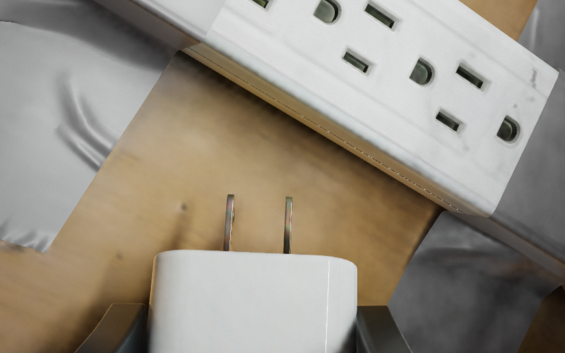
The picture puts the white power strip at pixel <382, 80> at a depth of 17.8 centimeters.
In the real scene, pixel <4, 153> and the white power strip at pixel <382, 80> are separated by 9.1 centimeters, point to point.
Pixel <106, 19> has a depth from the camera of 18.1 centimeters.
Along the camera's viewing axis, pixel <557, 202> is 19.5 centimeters out.
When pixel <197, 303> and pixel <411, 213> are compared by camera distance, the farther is pixel <411, 213>.
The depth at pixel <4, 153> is 17.8 centimeters.
